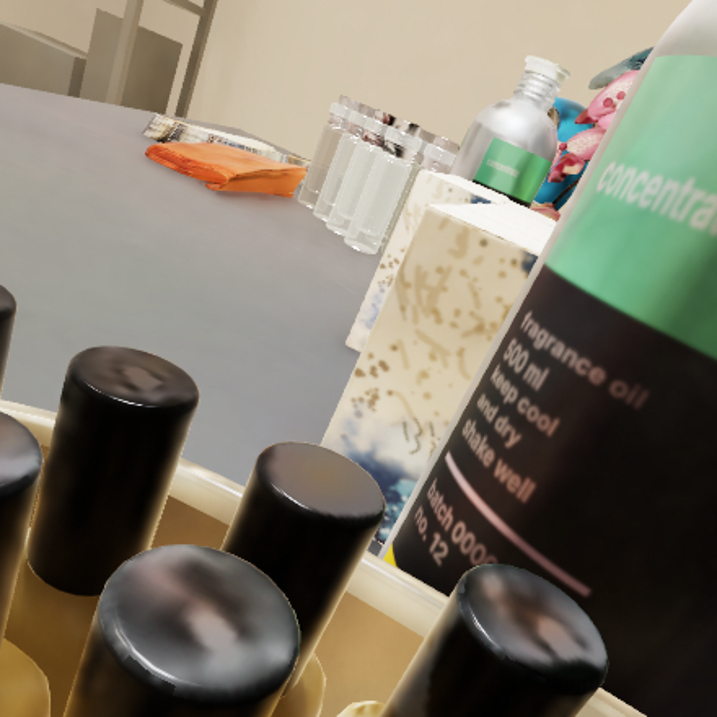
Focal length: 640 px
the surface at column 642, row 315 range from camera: 8.9 cm
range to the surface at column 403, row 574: 9.8 cm
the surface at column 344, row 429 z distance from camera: 17.8 cm
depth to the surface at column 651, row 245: 9.0 cm
